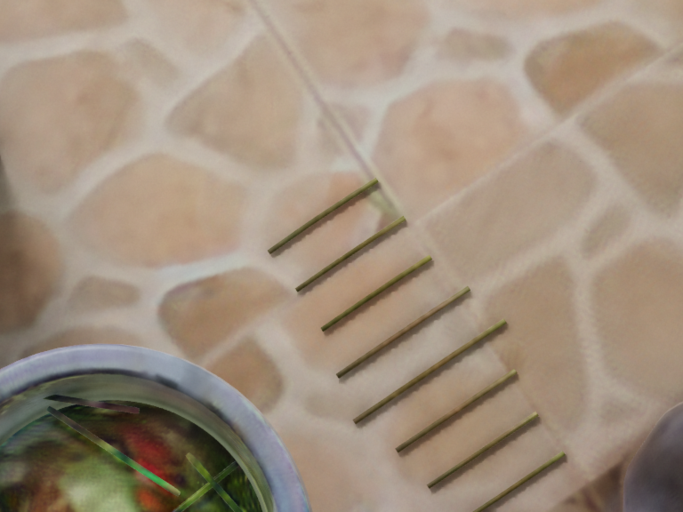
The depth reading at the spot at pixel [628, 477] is 8 ft.
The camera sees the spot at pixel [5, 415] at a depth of 7 ft.
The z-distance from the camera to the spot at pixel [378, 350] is 8 ft.
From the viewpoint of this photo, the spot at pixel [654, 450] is 8 ft away.
